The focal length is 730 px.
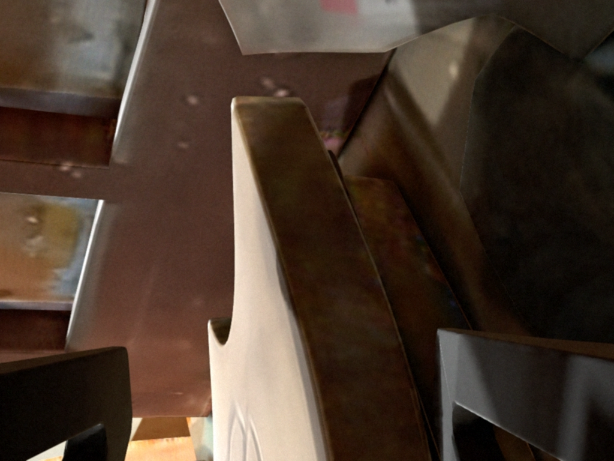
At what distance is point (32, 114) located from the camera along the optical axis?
0.238 m

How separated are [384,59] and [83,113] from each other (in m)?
0.099

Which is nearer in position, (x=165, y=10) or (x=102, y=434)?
(x=102, y=434)

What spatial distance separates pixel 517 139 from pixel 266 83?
0.273 feet

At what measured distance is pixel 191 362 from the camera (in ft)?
1.099

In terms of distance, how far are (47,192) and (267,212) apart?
0.132m

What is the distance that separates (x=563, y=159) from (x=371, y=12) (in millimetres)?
62

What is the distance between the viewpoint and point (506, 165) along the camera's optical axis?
16.5cm

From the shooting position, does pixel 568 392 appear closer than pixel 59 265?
Yes

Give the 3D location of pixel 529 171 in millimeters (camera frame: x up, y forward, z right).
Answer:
(12, 156, 47)

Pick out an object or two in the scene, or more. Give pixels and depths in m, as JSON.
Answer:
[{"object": "carved wooden ornament", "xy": [307, 286], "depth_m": 0.121}]

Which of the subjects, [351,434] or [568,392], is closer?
[568,392]

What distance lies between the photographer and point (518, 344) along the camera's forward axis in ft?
0.247

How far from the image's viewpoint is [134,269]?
0.899 feet

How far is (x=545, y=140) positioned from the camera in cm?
15.1

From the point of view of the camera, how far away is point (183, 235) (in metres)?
0.264

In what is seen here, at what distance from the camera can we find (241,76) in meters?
0.212

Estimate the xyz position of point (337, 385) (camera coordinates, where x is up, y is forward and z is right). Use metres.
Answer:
(-0.024, 0.112, 0.005)
